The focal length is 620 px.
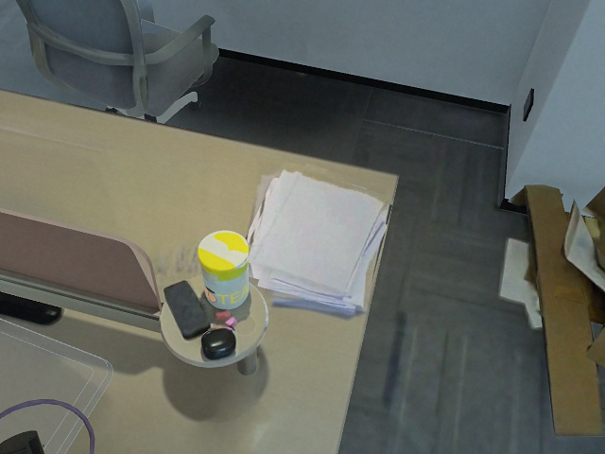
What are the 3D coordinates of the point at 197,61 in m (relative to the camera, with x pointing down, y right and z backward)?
(-0.606, -0.387, -2.263)

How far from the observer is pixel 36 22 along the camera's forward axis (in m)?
2.024

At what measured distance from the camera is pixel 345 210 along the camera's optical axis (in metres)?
1.416

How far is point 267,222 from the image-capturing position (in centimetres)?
139.0

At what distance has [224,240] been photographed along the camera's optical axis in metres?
1.030

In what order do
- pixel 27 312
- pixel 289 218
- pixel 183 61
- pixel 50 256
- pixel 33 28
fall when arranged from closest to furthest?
pixel 50 256, pixel 27 312, pixel 289 218, pixel 33 28, pixel 183 61

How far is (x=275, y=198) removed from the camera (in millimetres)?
1439

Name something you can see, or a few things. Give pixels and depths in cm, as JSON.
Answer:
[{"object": "black rectangular slab", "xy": [182, 300], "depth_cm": 106.9}, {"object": "pink desk divider panel", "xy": [134, 283], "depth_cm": 105.3}]

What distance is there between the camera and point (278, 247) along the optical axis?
4.389 feet

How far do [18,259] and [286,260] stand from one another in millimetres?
521

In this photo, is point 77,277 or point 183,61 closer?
point 77,277

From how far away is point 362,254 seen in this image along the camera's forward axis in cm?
133.5

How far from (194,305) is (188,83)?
1.357 meters

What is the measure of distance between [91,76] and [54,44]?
143 mm

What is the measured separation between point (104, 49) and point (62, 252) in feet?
3.636

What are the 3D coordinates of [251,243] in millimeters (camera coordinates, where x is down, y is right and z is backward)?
(36, -111, -1350)

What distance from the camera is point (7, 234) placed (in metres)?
1.043

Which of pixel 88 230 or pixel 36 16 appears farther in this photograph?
pixel 36 16
